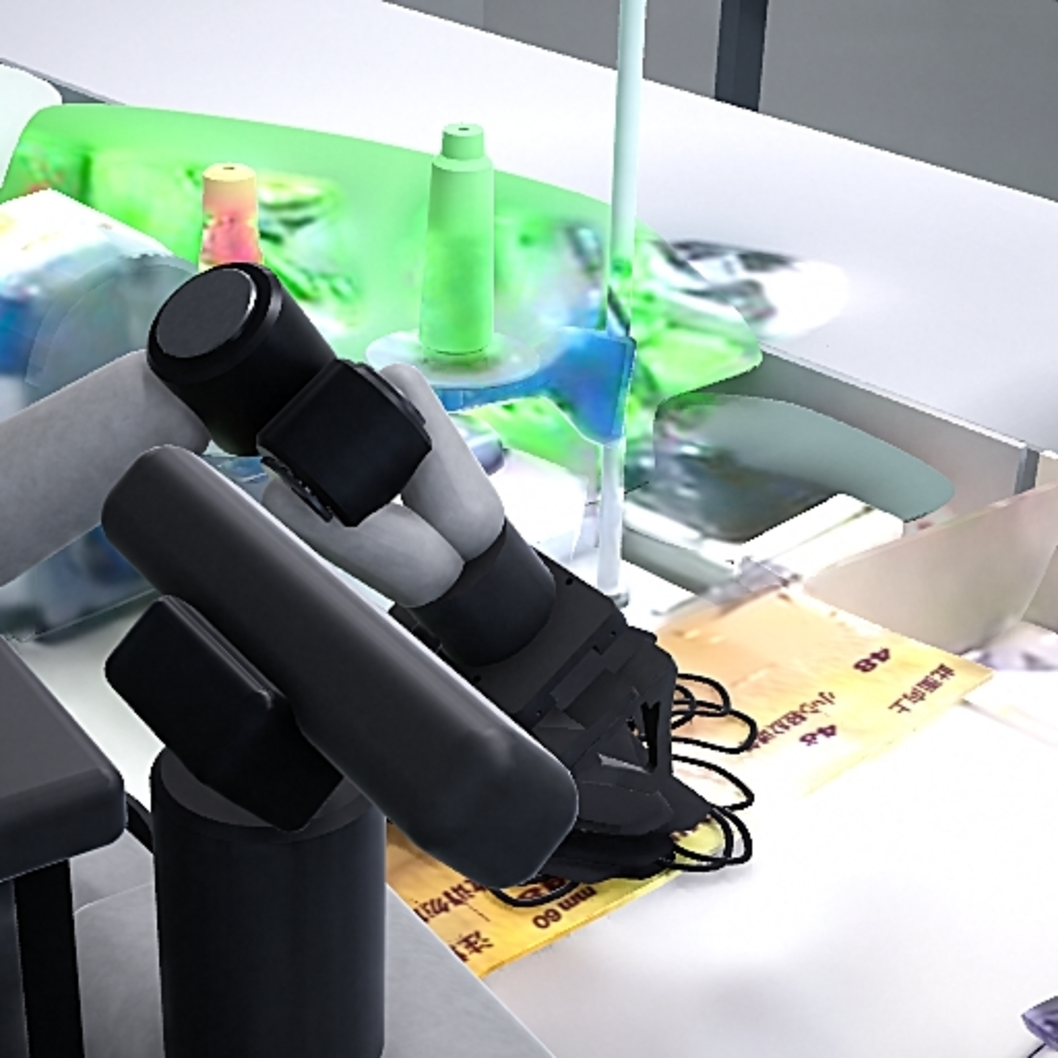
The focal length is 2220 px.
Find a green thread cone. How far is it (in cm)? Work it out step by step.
Location: (453, 296)
Opposite edges: (455, 123), (455, 365)
Span in the image = 365 - 123 = 242 px
Real span ≈ 14.8 cm
Distance = focal length * real span / span in the image = 2220 * 14.8 / 242 = 135.8 cm
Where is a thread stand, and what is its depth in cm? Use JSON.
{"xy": [594, 408], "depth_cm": 143.1}
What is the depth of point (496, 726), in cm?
48.8
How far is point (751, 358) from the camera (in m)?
1.867
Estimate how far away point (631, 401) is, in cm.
178.2
